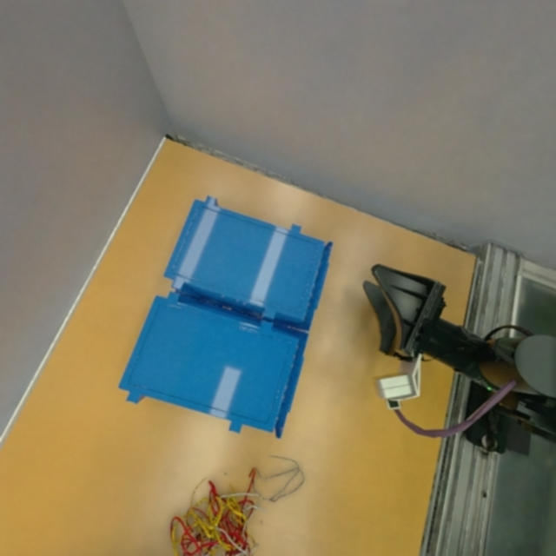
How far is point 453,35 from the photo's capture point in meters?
0.239

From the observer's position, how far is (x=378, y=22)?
0.816 feet

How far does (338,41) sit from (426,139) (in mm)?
181

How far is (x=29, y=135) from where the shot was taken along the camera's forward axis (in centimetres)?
26.8

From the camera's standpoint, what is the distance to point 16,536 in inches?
14.07

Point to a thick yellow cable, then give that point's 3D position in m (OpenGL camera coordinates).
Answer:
(214, 531), at (-0.094, -0.374, -0.350)

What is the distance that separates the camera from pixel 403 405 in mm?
447

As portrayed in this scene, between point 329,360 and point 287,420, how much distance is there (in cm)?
12.9

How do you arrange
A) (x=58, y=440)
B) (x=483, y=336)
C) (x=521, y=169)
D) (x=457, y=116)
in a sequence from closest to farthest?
(x=457, y=116)
(x=521, y=169)
(x=58, y=440)
(x=483, y=336)

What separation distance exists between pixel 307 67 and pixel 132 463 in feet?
2.128

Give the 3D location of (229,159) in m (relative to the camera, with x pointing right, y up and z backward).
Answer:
(-0.113, 0.278, -0.556)

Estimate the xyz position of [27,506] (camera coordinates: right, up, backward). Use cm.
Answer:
(-38.5, -35.2, -36.5)

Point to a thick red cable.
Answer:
[189,535]

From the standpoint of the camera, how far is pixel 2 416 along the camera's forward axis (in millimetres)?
372

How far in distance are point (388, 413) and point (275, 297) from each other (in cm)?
32.1

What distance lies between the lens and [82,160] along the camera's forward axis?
1.122 feet

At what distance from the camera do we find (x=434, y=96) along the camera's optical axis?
295 millimetres

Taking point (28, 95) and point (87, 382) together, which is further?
point (87, 382)

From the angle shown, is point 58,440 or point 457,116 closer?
point 457,116
